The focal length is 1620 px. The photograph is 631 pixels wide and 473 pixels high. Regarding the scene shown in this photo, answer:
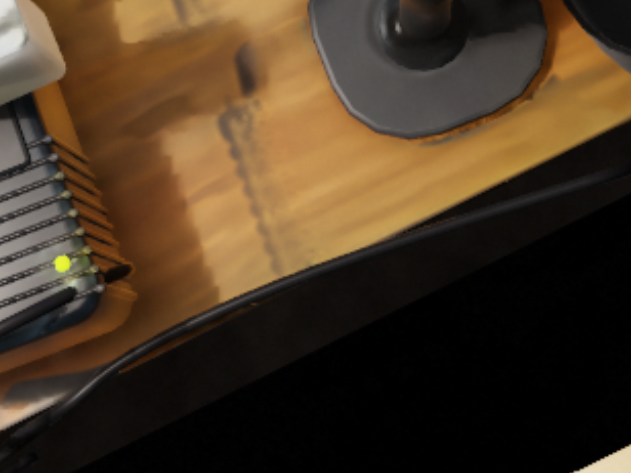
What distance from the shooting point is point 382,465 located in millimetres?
887

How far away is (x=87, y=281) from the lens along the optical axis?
57.7 cm

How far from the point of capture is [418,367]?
0.89 metres

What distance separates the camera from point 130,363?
2.070 ft

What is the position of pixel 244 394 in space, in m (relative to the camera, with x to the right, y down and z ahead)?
(-0.039, 0.087, 0.894)

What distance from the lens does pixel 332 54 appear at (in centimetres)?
64.0

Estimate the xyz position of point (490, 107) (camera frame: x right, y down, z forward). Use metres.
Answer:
(0.068, -0.050, 0.633)

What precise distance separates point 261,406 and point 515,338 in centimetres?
14.3

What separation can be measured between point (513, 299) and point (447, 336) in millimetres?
41

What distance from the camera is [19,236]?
0.58 meters

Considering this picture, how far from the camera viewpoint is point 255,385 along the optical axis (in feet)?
2.93

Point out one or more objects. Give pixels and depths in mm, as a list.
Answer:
- black stand (394, 46): 631 mm

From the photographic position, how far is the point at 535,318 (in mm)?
887
